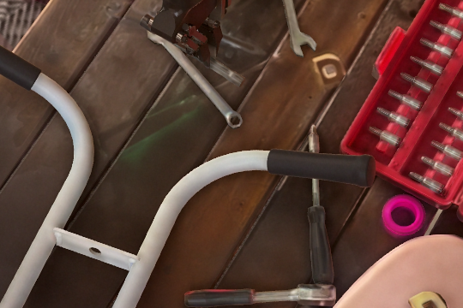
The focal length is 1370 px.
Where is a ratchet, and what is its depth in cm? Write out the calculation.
Pixel: (325, 292)
Endpoints: (184, 296), (336, 295)
Apparent size = sqrt((336 - 184)^2 + (296 - 295)^2) = 152 px
Real size: about 14.6 cm
Depth = focal length * real size / apparent size = 1370 * 14.6 / 152 = 131.6 cm
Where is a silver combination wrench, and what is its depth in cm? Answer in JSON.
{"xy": [183, 59], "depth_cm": 143.2}
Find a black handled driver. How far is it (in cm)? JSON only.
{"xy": [326, 270], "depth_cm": 132.9}
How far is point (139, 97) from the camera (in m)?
1.421
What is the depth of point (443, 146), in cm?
138.1
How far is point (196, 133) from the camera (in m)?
1.406
